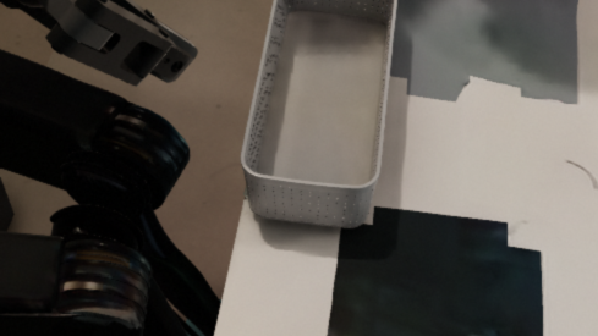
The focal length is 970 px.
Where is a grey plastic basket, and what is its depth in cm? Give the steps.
Pixel: (333, 100)
Endpoints: (256, 81), (387, 98)
Span in pixels = √((387 - 256)² + (98 - 81)²) = 132 px
Real span ≈ 10.0 cm
Depth = focal length · real span / span in pixels = 970 · 10.0 / 132 = 73.5 cm
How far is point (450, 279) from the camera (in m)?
0.717
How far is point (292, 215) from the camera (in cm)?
72.1
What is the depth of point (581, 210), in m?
0.766
